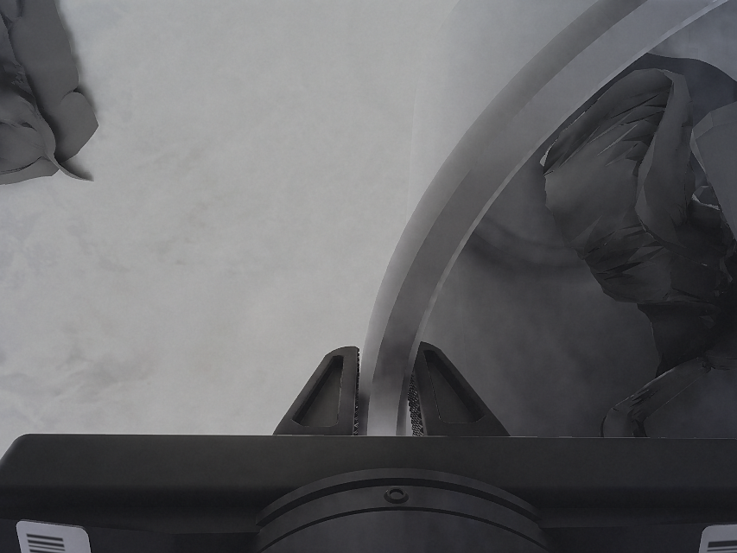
Prompt: the depth at the spot at pixel <369, 419>?
Response: 16.1 cm

Prompt: the depth at the spot at pixel <569, 473>?
Response: 10.3 cm

Prompt: the depth at the spot at pixel <330, 283>?
Response: 69.3 cm

Prompt: the depth at the spot at pixel <436, 60>?
Response: 30.5 cm

Prompt: the depth at the spot at pixel <530, 338>?
Response: 35.3 cm

Prompt: the depth at the spot at pixel <376, 503>?
Response: 9.0 cm

Prompt: How far off is the spot at pixel <13, 452> from whoever took this picture?
Response: 10.6 cm

